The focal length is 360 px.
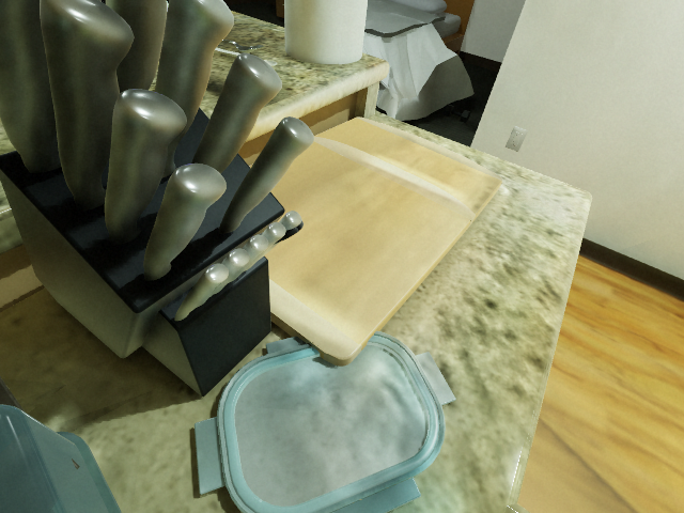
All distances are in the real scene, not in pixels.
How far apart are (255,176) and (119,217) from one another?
0.066 meters

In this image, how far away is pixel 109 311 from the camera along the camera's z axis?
242 mm

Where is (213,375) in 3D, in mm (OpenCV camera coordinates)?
(-113, 105, 318)

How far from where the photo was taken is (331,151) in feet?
2.068

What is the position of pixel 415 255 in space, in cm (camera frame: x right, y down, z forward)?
(9.6, -0.1, 45.9)

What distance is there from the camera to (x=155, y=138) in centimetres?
12.8

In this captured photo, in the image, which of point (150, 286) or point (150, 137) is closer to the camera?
point (150, 137)

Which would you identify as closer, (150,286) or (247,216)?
(150,286)

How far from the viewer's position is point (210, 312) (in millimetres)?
266

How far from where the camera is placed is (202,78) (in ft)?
0.539

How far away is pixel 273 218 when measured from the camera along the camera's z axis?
270 millimetres

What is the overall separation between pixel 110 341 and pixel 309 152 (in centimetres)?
42.1

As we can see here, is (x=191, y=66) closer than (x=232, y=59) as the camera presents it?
Yes

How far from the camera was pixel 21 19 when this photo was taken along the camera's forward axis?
121 millimetres

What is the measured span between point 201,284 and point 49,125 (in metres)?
0.099

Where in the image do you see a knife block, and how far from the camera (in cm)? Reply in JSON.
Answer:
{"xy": [113, 219], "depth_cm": 17.2}

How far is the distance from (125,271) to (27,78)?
10.0 centimetres

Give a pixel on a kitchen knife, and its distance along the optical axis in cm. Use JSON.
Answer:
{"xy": [274, 154], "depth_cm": 16.8}

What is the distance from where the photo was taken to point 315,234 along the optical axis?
0.470 metres
